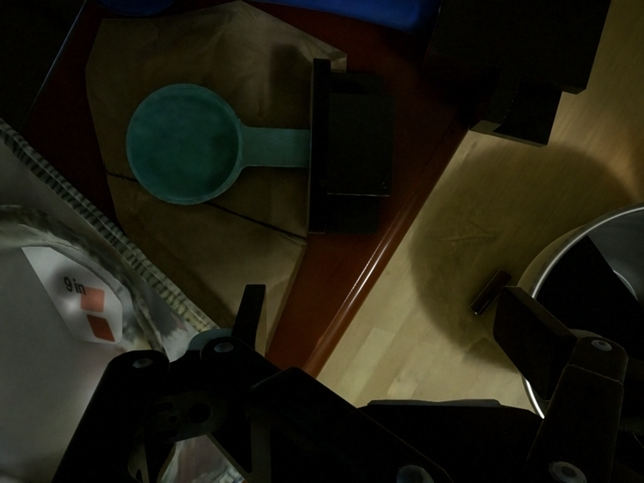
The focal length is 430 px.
depth from camera for the turquoise scoop at 352,160
Options: 1028mm | 236mm | 2144mm | 493mm
236mm
Which is nearest the camera out of the battery at 479,309 and the spot at 80,21?
Options: the spot at 80,21 | the battery at 479,309
the spot at 80,21
How far is the spot at 227,356 from me, looking through this camera?
Options: 65mm | 104mm
104mm
Tell me how far it is between the spot at 519,448 and the battery at 479,309.
Options: 1834mm | 360mm | 1066mm | 620mm
360mm
From where this photo was taken, how far away is the spot at 458,341?
Options: 230mm | 440mm | 845mm
440mm
Let me know the depth of the spot at 495,416.
Options: 133mm | 92mm
92mm
Does the spot at 577,151 appear closer to the camera than the spot at 519,448 in this picture?
Options: No | Yes
No
